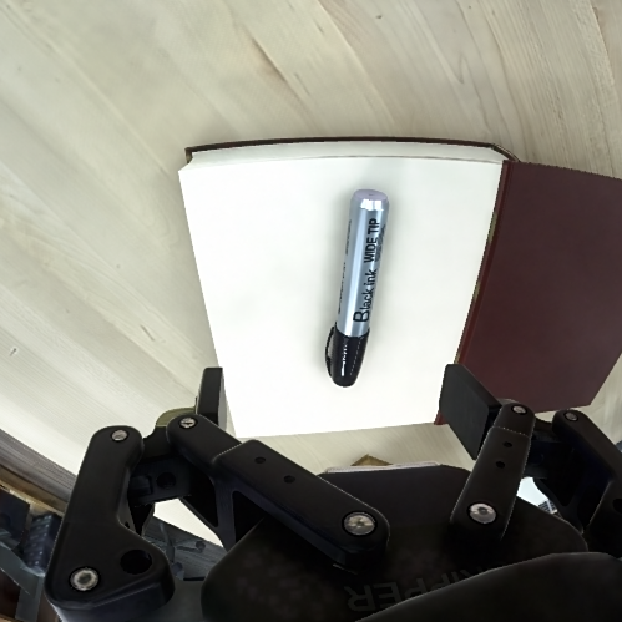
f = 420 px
1. With respect to the gripper, is the point at (59, 143) located on the left or on the right?
A: right
B: left
B: left
2. sideways move needed to align with the point at (81, 34)?
A: right by 5.1 inches
B: left by 5.1 inches
B: left by 5.1 inches
3. Sideways, where's the point at (268, 252) compared to the fingertips?
A: right by 0.9 inches
B: left by 0.9 inches
B: left by 0.9 inches
4. How far in front of the end effector tip, along its axis, is the point at (59, 143)?
A: 1.7 inches
B: 4.0 inches
C: 2.6 inches
B: 4.0 inches
5. Along the gripper's pointing direction, how far is the fingertip plane from the point at (81, 34)?
A: 2.0 inches
B: 3.1 inches
C: 1.3 inches
D: 0.8 inches
B: 3.1 inches
6. In the wrist image, what vertical offset does the point at (268, 252) have from the end effector's pointing axis?
A: up by 1.4 inches
B: down by 1.4 inches
A: up by 1.4 inches
